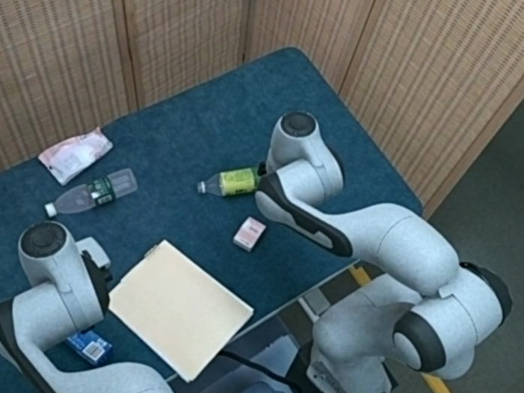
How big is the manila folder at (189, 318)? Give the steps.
Physical span ≈ 29.8 cm
Opposite edges: (134, 267), (221, 347)
Span in the image = √((221 − 134)² + (347 − 267)²) = 118 px
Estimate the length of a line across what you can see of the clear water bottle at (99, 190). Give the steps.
Physical span ≈ 20.6 cm
Opposite edges: (54, 208), (135, 178)
Span in the image = √((135 − 54)² + (208 − 178)²) = 86 px
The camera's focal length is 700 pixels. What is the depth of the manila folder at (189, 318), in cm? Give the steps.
Depth = focal length × physical span ÷ span in the image = 700 × 29.8 ÷ 118 = 176.8 cm
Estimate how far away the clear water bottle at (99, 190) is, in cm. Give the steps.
Depth = focal length × physical span ÷ span in the image = 700 × 20.6 ÷ 86 = 167.7 cm
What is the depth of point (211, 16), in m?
2.388
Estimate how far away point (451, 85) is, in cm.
194.9
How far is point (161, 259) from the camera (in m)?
1.757
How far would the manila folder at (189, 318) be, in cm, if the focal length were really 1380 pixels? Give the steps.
Depth = focal length × physical span ÷ span in the image = 1380 × 29.8 ÷ 118 = 348.5 cm
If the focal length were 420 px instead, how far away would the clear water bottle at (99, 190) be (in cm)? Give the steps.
Depth = focal length × physical span ÷ span in the image = 420 × 20.6 ÷ 86 = 100.6 cm
